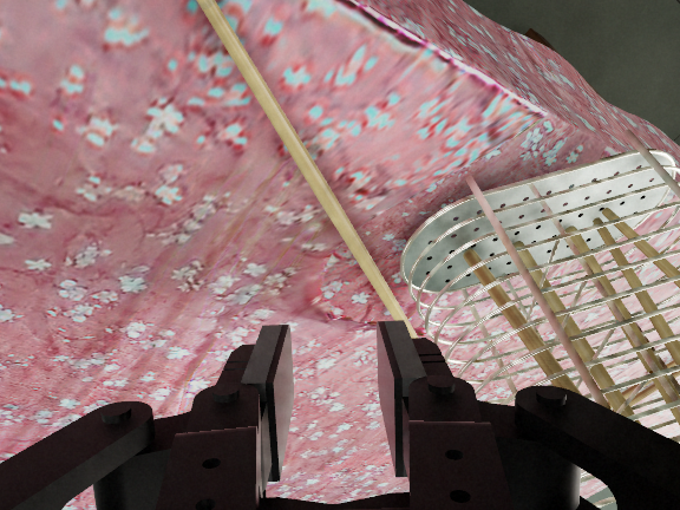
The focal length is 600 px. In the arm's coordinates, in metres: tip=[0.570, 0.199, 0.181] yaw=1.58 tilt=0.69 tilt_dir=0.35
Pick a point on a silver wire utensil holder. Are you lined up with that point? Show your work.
Silver wire utensil holder: pixel (450, 270)
Going straight down, the gripper lands at: (245, 108)
Error right in the image ≈ 0.094 m
Error up in the image ≈ -0.126 m
Image right, in the arm's axes = (cos(yaw), sin(yaw)) = (cos(1.58), sin(1.58)) = (-0.009, 1.000)
Image up, in the arm's axes = (-sin(yaw), cos(yaw)) = (-1.000, -0.009)
Move = error right · image right + error up · image up = 0.094 · (-0.009, 1.000) + (-0.126) · (-1.000, -0.009) = (0.125, 0.095) m
Target = tip + move = (0.570, 0.199) + (0.125, 0.095) = (0.695, 0.294) m
Length of the move = √(0.125² + 0.095²) = 0.157 m
Lined up (within 0.02 m)? 0.157 ≥ 0.02, so no
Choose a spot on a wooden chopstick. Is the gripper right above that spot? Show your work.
Wooden chopstick: pixel (357, 250)
Going straight down, the gripper lands at: (245, 108)
Error right in the image ≈ 0.041 m
Error up in the image ≈ -0.089 m
Image right, in the arm's axes = (cos(yaw), sin(yaw)) = (cos(1.58), sin(1.58)) = (-0.009, 1.000)
Image up, in the arm's axes = (-sin(yaw), cos(yaw)) = (-1.000, -0.009)
Move = error right · image right + error up · image up = 0.041 · (-0.009, 1.000) + (-0.089) · (-1.000, -0.009) = (0.089, 0.042) m
Target = tip + move = (0.570, 0.199) + (0.089, 0.042) = (0.659, 0.241) m
Length of the move = √(0.089² + 0.042²) = 0.098 m
Lined up (within 0.02 m)? 0.098 ≥ 0.02, so no
